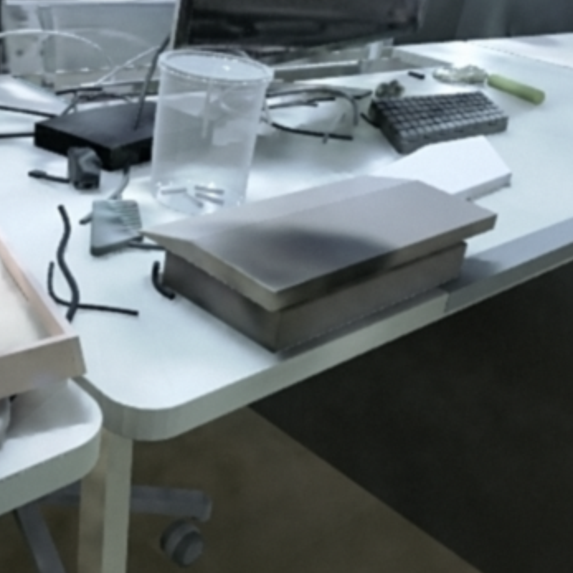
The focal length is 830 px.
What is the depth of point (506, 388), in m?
1.940
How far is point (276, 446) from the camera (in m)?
1.648
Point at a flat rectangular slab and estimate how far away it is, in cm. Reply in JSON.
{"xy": [301, 256], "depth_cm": 61.4}
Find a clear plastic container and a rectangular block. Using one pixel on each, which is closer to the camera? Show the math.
Clear plastic container: pixel (192, 151), depth ≈ 77.0 cm
Rectangular block: pixel (251, 319), depth ≈ 59.0 cm
Comparison: 59.0 < 77.0
Closer to the camera: rectangular block
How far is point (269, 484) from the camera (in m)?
1.542
